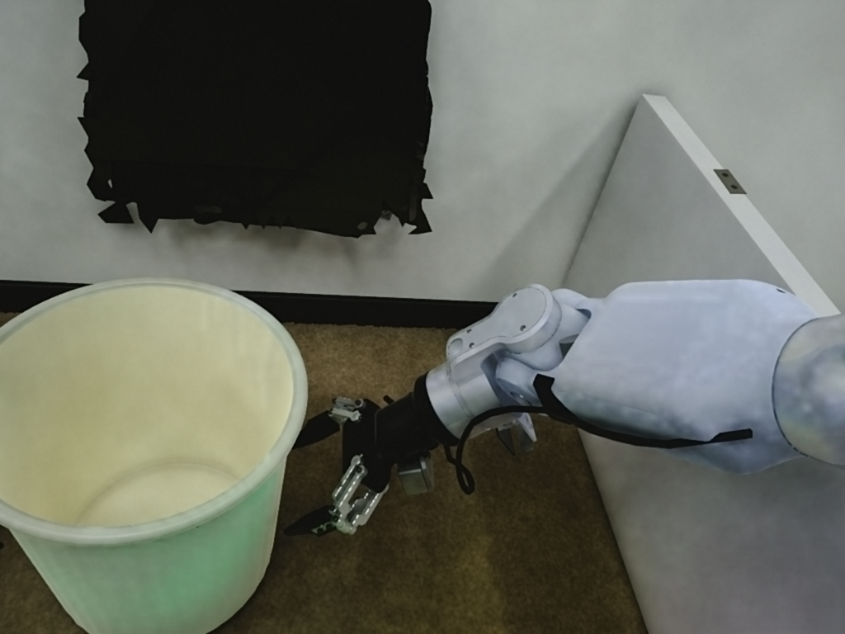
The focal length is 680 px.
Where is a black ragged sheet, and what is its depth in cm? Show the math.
Pixel: (349, 111)
Endpoints: (78, 119), (430, 119)
Apparent size = 430 - 78 = 352 px
True size ~ 34.3 cm
Distance = focal length * true size / apparent size = 680 * 34.3 / 352 = 66.3 cm
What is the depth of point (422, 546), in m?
0.76
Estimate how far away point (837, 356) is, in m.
0.29
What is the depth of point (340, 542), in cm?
74.7
